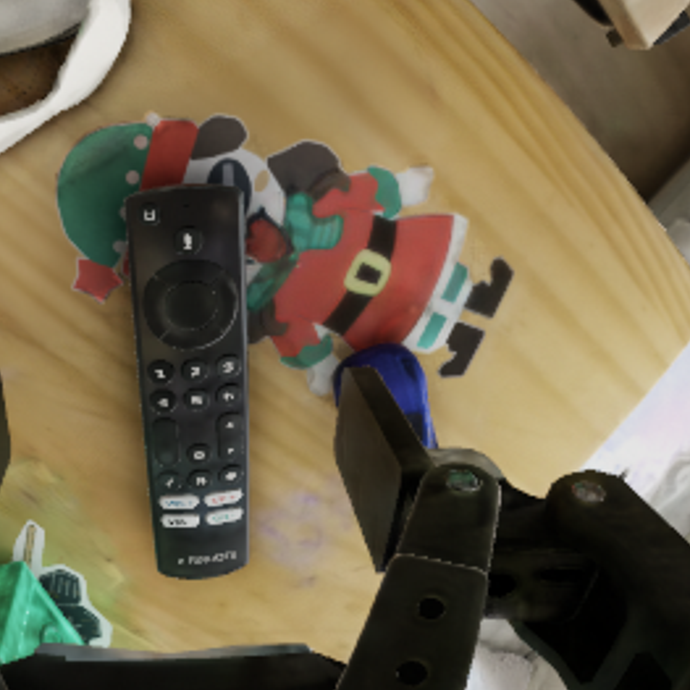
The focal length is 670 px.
### Report the point-to-point distance between the spot at (x=297, y=98) and the black remote control near (x=198, y=520).
(A) 7.4 centimetres (B) 15.3 centimetres
B

### The black remote control near (x=198, y=520) — depth?
(A) 24.0 centimetres (B) 12.4 centimetres
A

### Need depth of the spot at (x=486, y=258) from the camera.
(A) 24.0 centimetres (B) 34.4 centimetres
A

### The spot at (x=297, y=98) is how far from the camera?
(A) 20.2 centimetres (B) 6.1 centimetres (C) 11.1 centimetres
A

### Where along the depth axis is the spot at (x=607, y=481), counting from the camera?
(A) 18.1 centimetres (B) 9.7 centimetres
B

### depth from camera for the spot at (x=581, y=544)
(A) 8.8 centimetres (B) 13.5 centimetres
A

### Quick one: depth of the spot at (x=284, y=539)?
(A) 27.1 centimetres (B) 45.5 centimetres
A

